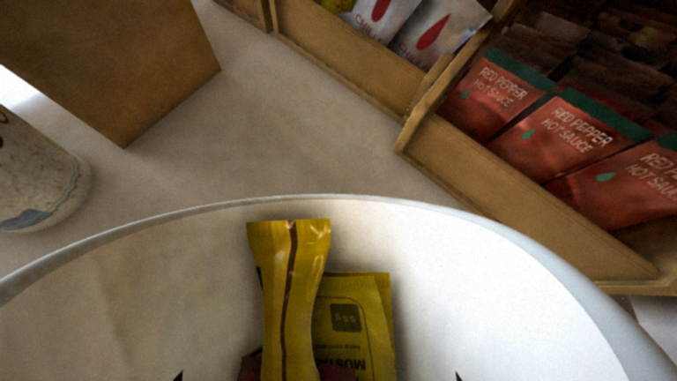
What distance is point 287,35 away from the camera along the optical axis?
8.77 inches

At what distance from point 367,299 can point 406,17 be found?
17.4 centimetres

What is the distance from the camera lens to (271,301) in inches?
2.75

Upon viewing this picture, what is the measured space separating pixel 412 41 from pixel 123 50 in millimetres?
188

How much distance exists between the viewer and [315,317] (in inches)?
3.05

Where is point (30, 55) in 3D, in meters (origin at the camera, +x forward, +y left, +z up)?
(0.112, 0.151, 0.066)

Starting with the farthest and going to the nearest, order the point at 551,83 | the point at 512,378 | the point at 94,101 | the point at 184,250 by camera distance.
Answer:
the point at 94,101
the point at 551,83
the point at 184,250
the point at 512,378

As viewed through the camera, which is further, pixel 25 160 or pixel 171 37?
pixel 171 37

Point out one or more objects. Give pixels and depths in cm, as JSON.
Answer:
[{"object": "hot sauce sachet", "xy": [476, 105], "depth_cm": 14.3}]

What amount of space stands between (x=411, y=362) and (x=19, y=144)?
210mm

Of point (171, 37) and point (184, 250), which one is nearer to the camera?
point (184, 250)

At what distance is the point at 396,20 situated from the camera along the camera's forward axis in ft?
0.512

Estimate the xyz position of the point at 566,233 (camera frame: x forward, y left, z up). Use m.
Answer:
(0.136, -0.135, -0.025)

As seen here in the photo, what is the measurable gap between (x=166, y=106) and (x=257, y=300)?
0.185 meters

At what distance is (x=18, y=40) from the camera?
107 mm

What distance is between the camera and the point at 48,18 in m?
0.111

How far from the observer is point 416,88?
0.559 ft

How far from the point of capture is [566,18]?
0.143 m
